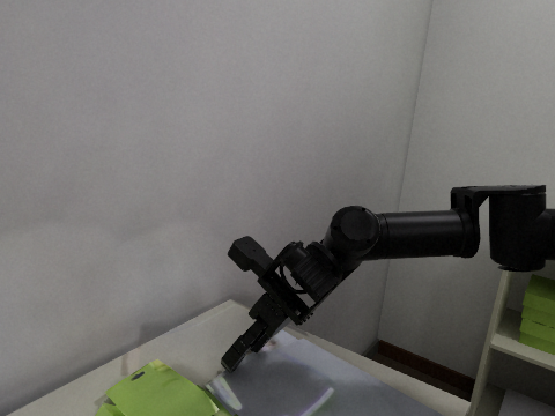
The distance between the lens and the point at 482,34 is 1.69 m.
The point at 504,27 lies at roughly 1.65 m from the camera.
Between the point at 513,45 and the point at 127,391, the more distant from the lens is the point at 513,45.
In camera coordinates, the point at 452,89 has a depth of 1.80 m.
